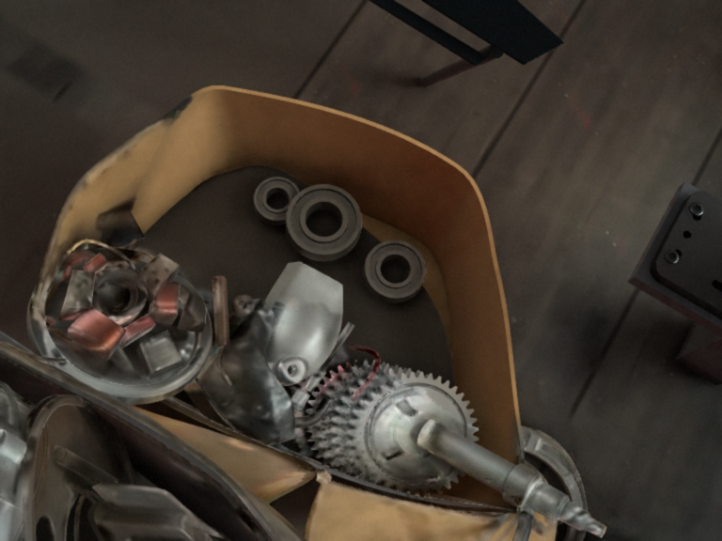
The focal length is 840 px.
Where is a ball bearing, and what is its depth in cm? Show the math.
Location: (347, 212)
Opposite edges: (285, 222), (361, 222)
Span in pixels = 361 - 285 = 76 px
True span: about 5.5 cm
Depth = focal length * true span / span in pixels = 840 * 5.5 / 76 = 60.8 cm
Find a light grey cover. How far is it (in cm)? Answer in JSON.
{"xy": [306, 293], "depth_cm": 54.6}
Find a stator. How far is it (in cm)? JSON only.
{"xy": [131, 314], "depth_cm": 49.3}
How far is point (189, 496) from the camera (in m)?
0.50
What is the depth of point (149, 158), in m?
0.56
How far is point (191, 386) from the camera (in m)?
0.53
